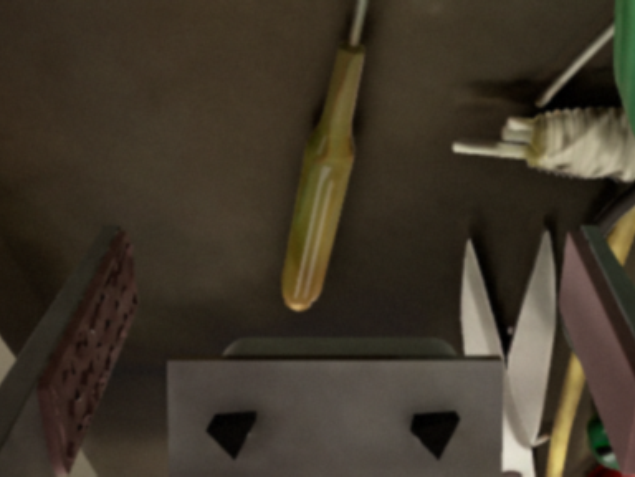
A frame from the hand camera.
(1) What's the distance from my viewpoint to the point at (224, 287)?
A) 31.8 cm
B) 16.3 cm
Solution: A
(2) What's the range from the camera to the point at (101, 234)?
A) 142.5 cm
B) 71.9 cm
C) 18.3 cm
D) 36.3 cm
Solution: C
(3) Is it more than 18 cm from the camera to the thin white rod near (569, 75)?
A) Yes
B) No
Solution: A
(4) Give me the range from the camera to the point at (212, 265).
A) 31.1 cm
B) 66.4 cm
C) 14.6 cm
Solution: A
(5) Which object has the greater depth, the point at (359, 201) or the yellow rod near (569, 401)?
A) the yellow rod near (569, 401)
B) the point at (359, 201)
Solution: A
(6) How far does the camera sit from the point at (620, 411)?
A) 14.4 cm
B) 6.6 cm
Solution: A
